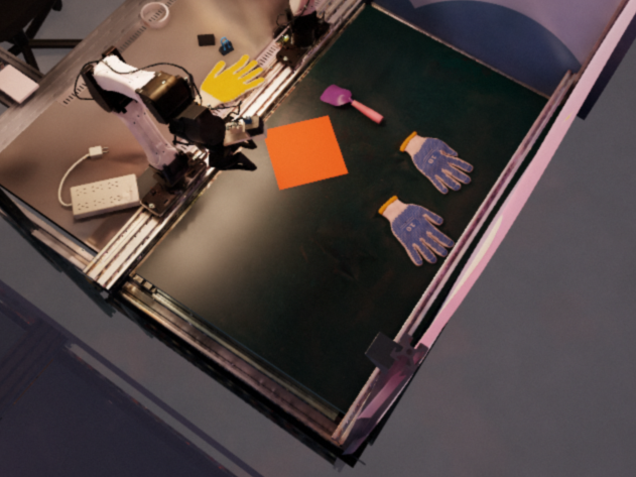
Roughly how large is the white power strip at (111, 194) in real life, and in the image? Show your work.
Physical size: about 17.5 cm
Edge pixels: (71, 203), (138, 189)
Size in pixels = sqrt((138 - 71)^2 + (203 - 189)^2) = 68 px
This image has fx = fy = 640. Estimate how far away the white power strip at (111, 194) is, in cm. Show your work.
Distance from the camera = focal length * physical size / size in pixels = 640 * 17.5 / 68 = 164.7 cm
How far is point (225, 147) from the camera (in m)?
1.336
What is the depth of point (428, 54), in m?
1.980
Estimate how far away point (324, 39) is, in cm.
199.4
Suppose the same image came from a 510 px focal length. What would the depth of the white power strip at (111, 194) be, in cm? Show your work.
Distance from the camera = focal length * physical size / size in pixels = 510 * 17.5 / 68 = 131.2 cm
